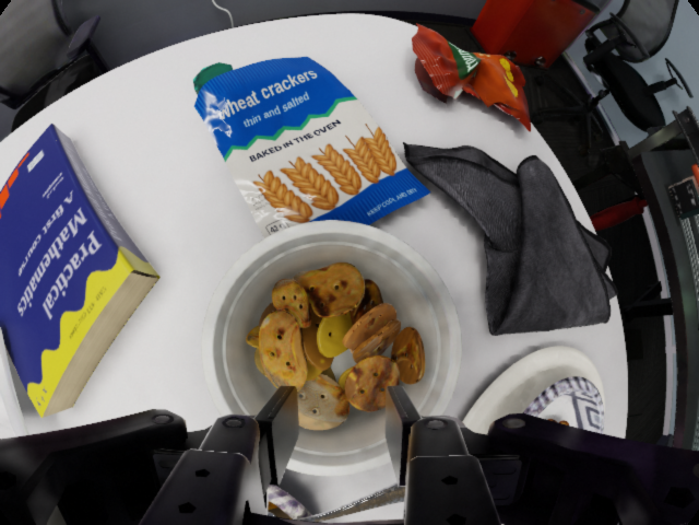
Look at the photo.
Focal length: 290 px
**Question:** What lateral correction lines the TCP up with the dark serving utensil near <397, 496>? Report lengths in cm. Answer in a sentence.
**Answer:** Measured sideways from the fingers, the position of the dark serving utensil near <397, 496> is 3.4 cm to the right.

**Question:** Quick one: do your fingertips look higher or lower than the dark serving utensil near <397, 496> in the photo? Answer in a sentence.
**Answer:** In the photo, the fingertips appear higher than the dark serving utensil near <397, 496>.

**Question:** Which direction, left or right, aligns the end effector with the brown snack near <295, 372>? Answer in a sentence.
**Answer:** To grasp the brown snack near <295, 372>, the jaws have to slide left.

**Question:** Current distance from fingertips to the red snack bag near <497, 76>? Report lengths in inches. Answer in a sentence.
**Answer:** From the end effector fingertips to the red snack bag near <497, 76> it is 12.5 in.

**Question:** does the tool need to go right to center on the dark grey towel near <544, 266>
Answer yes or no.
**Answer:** yes

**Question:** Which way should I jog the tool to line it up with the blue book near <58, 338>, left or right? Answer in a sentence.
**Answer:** To reach the blue book near <58, 338>, the hand has to go left.

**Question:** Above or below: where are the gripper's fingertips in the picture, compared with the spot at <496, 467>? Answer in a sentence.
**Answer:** In the picture, the gripper's fingertips are above the spot at <496, 467>.

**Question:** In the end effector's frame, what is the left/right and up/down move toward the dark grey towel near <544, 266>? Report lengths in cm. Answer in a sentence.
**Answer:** It's 16.9 cm to the right and 6.4 cm up in the gripper's frame.

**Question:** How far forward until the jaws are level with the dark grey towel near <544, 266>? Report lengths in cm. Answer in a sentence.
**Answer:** Along the tool axis, the dark grey towel near <544, 266> sits beyond the tool tip by 10.2 cm.

